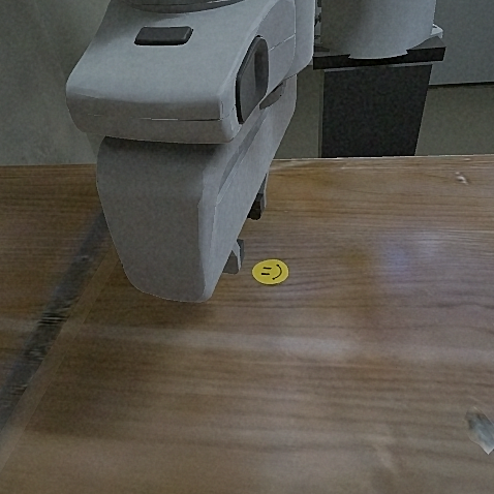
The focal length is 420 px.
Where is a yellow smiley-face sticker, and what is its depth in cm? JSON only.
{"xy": [267, 276], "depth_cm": 31.4}
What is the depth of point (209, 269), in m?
0.174
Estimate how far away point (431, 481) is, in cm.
20.3
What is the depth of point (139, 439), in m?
0.236
